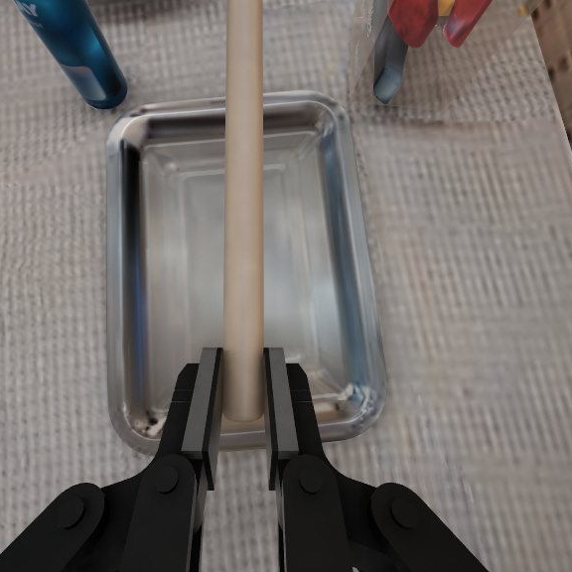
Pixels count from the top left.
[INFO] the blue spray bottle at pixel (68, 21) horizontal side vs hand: left
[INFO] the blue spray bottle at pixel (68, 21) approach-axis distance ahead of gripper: 17 cm
